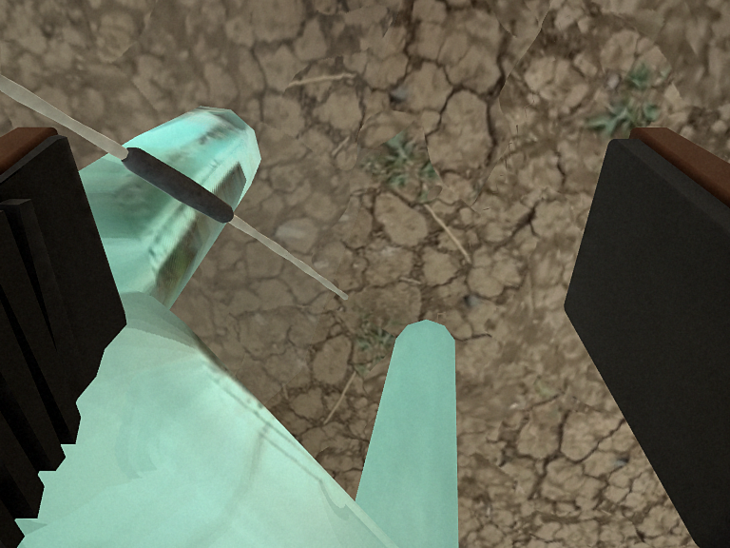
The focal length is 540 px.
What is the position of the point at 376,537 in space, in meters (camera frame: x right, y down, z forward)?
(0.005, 0.116, 0.236)

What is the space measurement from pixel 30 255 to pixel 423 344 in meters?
0.432

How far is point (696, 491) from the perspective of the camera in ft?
0.156

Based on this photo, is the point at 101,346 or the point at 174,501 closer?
the point at 101,346

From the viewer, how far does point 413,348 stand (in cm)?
46.8

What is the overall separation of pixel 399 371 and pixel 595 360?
37.6 centimetres

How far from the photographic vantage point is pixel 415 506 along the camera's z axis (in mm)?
293

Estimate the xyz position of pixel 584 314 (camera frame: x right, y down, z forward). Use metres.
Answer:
(0.028, 0.005, 0.069)

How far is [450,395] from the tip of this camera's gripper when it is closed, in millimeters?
372

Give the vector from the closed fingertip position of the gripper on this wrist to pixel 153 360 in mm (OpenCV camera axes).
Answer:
(-68, 34, 109)

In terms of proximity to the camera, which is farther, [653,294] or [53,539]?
[53,539]

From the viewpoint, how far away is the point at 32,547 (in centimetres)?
17.9

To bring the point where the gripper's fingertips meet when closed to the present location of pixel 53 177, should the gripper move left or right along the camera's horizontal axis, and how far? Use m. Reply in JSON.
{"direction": "left", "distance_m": 0.031}

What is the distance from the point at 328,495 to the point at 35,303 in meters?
0.194

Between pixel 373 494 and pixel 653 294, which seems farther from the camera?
pixel 373 494

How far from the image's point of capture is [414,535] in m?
0.274

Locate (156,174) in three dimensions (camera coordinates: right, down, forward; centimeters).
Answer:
(-5.6, -2.7, 14.5)

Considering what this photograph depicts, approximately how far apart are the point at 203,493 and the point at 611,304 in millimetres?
154

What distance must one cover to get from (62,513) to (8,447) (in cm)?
15.8

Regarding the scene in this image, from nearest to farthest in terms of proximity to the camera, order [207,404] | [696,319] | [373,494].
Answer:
[696,319] < [207,404] < [373,494]

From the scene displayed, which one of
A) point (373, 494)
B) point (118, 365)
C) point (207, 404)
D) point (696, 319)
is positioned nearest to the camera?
point (696, 319)

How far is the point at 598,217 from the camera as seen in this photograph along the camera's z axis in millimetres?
65

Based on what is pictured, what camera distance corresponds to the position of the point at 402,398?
1.298ft

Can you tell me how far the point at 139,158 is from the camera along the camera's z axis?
13.9 cm

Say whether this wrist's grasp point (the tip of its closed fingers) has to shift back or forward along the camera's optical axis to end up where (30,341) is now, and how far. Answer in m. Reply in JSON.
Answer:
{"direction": "back", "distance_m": 0.020}

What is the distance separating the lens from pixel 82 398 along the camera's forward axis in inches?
6.26

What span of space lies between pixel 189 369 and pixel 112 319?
0.126 meters
